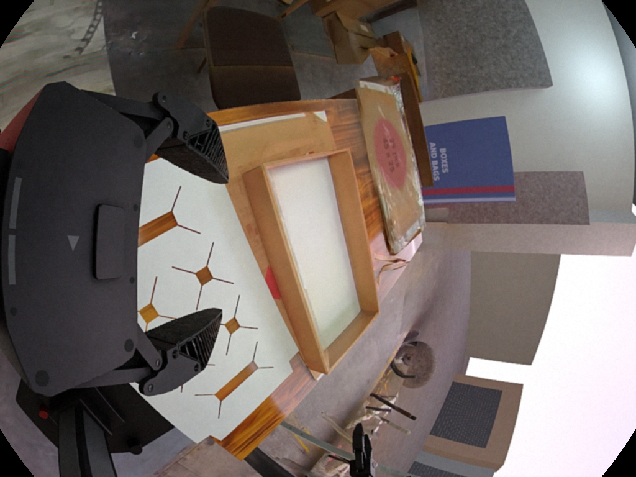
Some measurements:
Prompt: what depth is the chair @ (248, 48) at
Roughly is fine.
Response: 75 centimeters

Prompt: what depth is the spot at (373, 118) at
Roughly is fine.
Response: 80 centimeters

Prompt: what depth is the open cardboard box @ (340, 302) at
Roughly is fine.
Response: 67 centimeters

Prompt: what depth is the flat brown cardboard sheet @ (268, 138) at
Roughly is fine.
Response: 48 centimeters

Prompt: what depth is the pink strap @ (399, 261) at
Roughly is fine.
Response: 96 centimeters

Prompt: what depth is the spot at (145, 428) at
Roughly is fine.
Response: 60 centimeters

